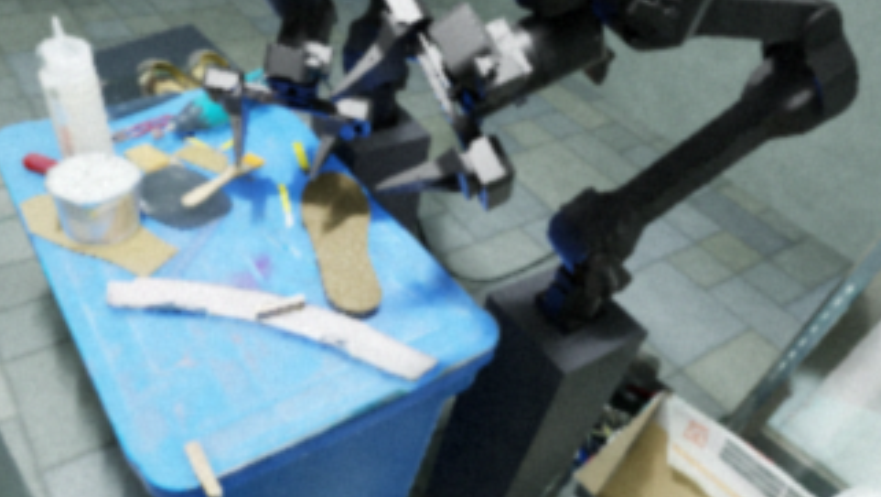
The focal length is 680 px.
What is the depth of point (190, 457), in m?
0.606
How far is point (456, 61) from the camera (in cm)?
46.3
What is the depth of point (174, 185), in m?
0.886
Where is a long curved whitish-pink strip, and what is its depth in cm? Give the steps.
Pixel: (168, 292)
Opposite edges: (124, 282), (438, 360)
Size in the image = √((438 - 124)² + (360 - 282)²) = 324 px
Actual size ≈ 35.6 cm
Distance = focal length × actual size / size in the image = 680 × 35.6 / 324 = 74.7 cm
